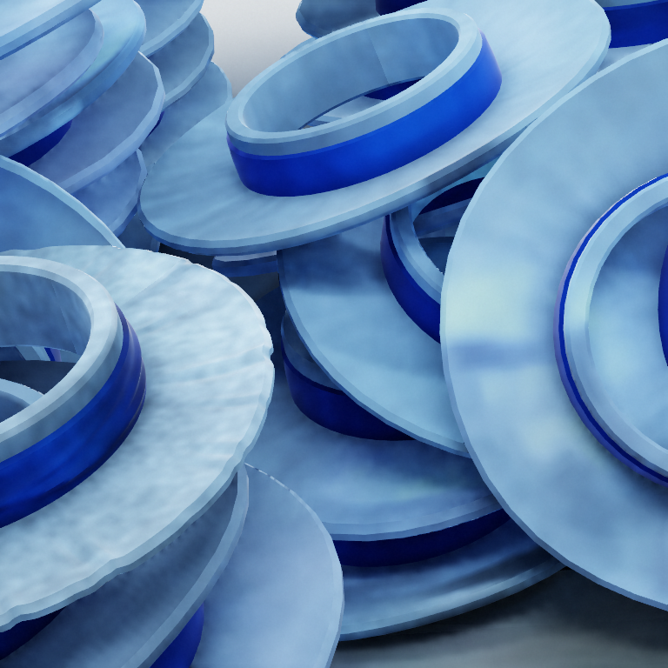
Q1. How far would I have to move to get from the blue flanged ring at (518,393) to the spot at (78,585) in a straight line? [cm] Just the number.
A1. 14.8

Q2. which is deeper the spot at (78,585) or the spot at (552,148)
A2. spot at (552,148)

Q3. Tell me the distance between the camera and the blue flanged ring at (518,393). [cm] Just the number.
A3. 41.5

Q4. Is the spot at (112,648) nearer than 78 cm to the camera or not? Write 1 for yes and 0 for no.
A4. 1

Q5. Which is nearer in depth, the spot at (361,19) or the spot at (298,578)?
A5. spot at (298,578)

